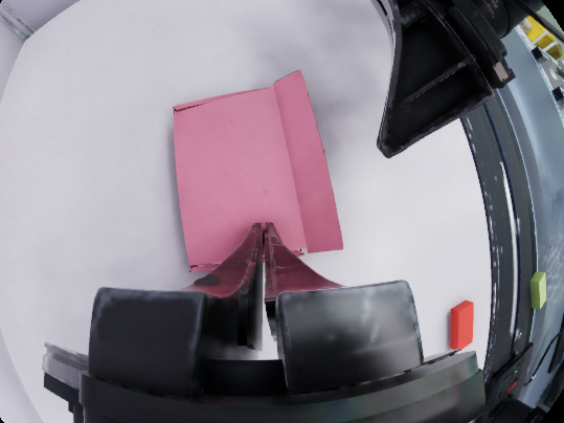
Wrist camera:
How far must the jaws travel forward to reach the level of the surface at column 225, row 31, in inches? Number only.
7.7

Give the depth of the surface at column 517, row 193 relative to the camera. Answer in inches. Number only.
7.2

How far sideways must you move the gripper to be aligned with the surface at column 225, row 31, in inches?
left: 1.4

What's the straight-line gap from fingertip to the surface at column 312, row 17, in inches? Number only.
9.4

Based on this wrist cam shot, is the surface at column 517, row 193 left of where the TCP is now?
no

